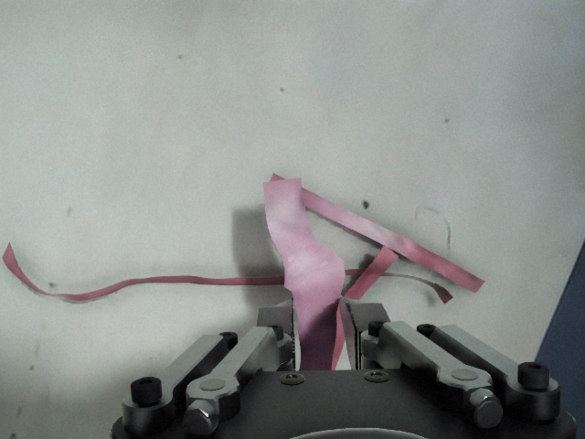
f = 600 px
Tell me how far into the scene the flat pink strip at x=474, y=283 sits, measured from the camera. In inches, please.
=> 10.8 inches
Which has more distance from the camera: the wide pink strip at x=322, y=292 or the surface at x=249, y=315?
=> The surface at x=249, y=315
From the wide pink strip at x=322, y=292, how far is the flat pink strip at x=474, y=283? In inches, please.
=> 3.4 inches
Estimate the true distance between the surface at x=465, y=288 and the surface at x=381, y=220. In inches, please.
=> 2.0 inches
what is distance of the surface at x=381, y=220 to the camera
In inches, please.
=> 10.7 inches
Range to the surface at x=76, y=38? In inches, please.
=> 10.2 inches
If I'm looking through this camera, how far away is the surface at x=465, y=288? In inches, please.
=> 10.8 inches
